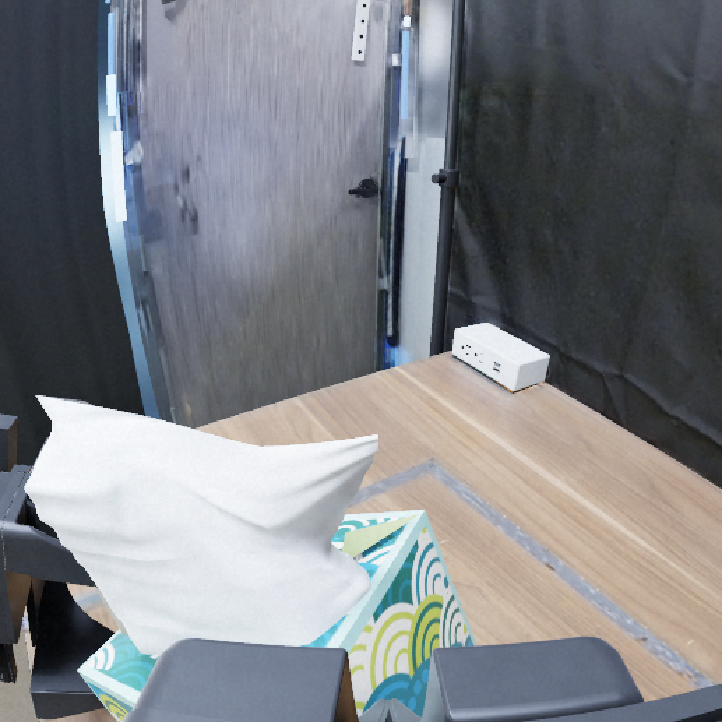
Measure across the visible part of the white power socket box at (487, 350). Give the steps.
Real size ~ 15.9 cm
Endpoints: (453, 332), (543, 381)
Apparent size = sqrt((543 - 453)**2 + (381 - 332)**2) = 102 px
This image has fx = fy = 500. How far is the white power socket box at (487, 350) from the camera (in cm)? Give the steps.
Distance = focal length * real size / apparent size = 500 * 15.9 / 102 = 77.9 cm
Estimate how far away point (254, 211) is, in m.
1.63
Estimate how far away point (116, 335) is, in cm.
148.9
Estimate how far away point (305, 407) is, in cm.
66.1
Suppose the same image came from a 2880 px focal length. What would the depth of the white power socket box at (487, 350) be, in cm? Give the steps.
Distance = focal length * real size / apparent size = 2880 * 15.9 / 102 = 448.9 cm
